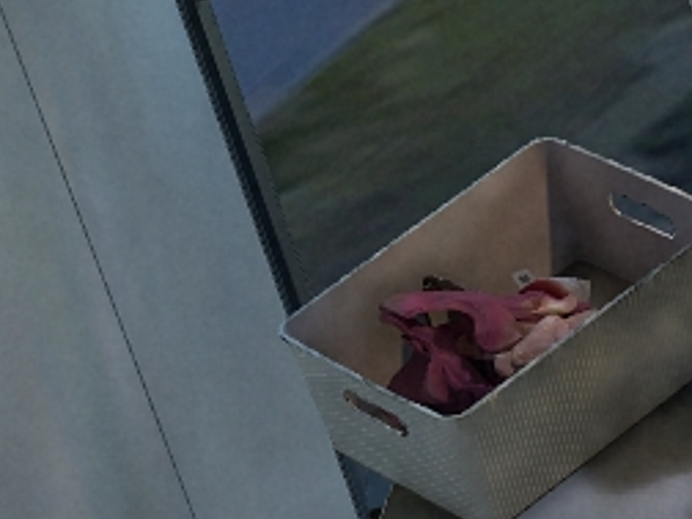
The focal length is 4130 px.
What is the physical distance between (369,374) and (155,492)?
0.256m

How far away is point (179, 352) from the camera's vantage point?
4662mm

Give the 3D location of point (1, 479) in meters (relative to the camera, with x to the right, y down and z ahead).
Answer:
(-0.301, 0.192, 3.611)

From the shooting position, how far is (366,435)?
164.30 inches

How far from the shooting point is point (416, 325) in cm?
418.7

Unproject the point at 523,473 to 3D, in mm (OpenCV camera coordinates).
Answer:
(175, 211, 4075)

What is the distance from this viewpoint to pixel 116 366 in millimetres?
4268

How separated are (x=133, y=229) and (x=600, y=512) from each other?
75.0 cm

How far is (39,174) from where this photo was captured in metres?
4.117

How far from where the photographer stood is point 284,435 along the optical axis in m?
5.276

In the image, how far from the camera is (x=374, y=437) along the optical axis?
163.83 inches

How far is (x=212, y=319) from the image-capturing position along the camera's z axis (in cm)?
494.5

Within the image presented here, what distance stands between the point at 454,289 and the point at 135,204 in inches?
19.72
